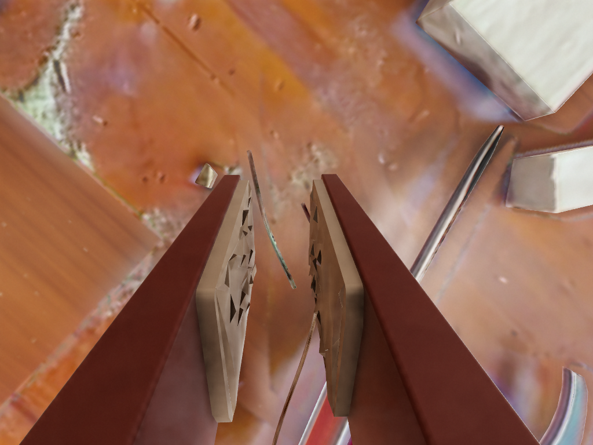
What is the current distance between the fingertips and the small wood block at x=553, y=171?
My estimate: 8.8 cm.

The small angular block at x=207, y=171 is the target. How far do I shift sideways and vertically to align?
Shift it 2.3 cm to the left and 0.4 cm up.

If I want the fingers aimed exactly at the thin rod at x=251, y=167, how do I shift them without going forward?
Needs 1.0 cm to the left and 0.5 cm up to point at the thin rod at x=251, y=167.

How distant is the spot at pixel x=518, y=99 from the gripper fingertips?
Roughly 8.7 cm.

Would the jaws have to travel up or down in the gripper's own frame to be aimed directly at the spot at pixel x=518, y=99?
In the end effector's frame, pointing straight at the spot at pixel x=518, y=99 requires the gripper to move up.

